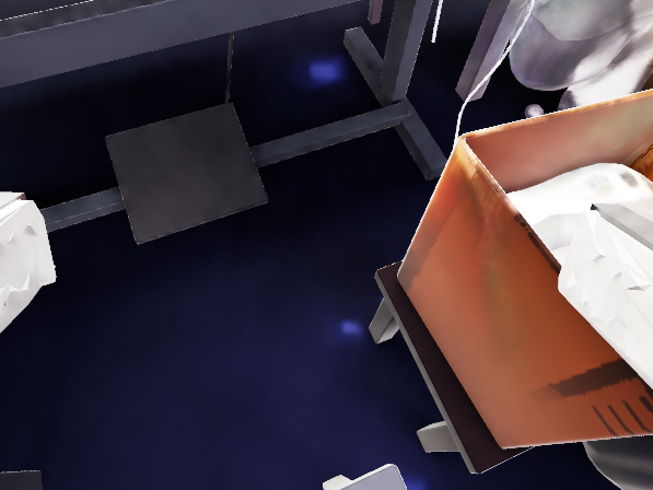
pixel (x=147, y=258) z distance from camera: 34.9 inches
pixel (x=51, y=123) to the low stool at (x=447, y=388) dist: 41.4 inches
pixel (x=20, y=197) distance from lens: 2.6 inches
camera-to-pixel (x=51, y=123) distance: 40.3 inches
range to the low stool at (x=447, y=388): 21.3 inches
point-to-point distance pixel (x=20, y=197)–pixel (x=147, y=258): 34.7 inches
